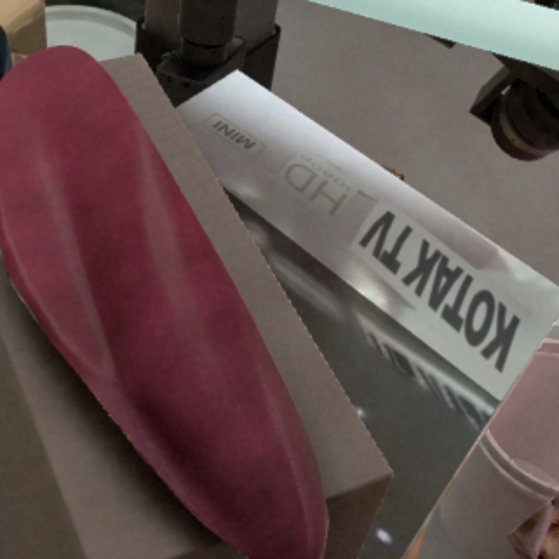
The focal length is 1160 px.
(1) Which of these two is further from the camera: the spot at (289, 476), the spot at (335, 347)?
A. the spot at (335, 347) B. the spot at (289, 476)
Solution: A
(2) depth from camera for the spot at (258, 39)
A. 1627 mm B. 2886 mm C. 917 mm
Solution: A
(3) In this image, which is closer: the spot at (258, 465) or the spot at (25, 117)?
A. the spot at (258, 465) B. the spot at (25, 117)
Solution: A
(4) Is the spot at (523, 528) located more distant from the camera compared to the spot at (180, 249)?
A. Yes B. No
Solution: A
